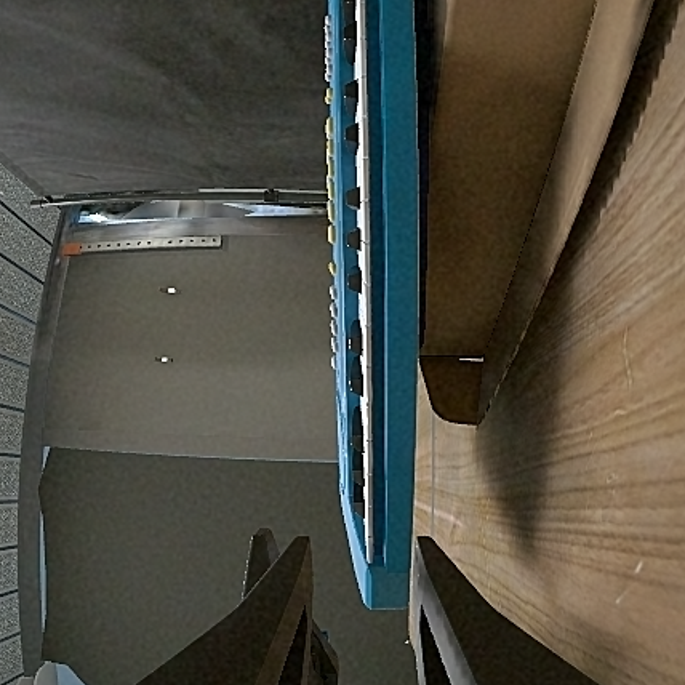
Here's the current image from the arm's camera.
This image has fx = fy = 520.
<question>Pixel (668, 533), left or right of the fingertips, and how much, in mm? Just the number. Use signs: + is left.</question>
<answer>-90</answer>
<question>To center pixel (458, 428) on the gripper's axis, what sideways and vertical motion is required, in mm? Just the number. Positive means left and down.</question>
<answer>(-88, 146)</answer>
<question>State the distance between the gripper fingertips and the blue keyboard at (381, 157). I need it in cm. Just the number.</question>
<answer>15.0</answer>
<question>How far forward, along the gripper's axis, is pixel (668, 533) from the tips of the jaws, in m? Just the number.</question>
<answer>0.016</answer>
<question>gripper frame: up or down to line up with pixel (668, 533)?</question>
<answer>down</answer>
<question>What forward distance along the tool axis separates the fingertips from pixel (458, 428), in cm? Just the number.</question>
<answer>30.9</answer>
